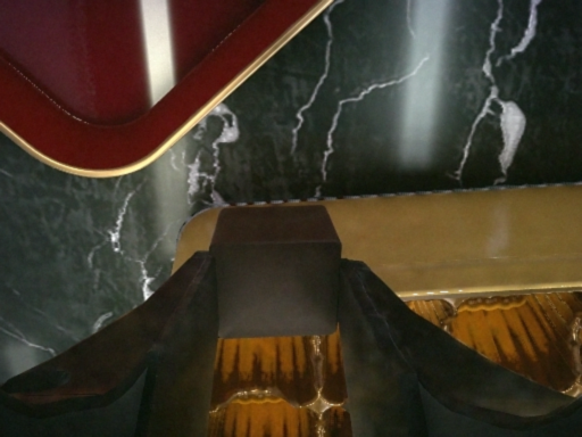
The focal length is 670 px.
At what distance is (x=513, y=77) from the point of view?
0.731 feet

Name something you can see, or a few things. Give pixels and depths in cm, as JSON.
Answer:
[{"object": "dark square chocolate", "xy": [294, 265], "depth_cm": 14.3}]

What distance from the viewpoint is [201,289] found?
122mm

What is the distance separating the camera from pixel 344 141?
0.23m

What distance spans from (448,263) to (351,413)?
8.0 cm

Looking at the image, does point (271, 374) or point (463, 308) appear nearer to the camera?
point (271, 374)

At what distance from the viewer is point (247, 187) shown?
24.3 cm

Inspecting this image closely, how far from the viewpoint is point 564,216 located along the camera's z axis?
22.4 cm

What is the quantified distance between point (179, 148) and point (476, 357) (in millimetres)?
163

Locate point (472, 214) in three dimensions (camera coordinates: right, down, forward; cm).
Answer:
(6.2, -0.1, 22.9)

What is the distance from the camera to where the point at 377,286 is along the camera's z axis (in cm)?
12.6

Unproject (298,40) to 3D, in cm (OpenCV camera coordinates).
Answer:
(0.2, -5.7, 21.5)

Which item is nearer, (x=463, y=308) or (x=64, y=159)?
(x=64, y=159)

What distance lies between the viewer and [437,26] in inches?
8.41

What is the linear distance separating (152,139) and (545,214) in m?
0.13

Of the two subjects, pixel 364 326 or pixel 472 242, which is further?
pixel 472 242

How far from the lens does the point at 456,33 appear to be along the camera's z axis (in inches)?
8.46

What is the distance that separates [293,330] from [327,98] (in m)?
0.10
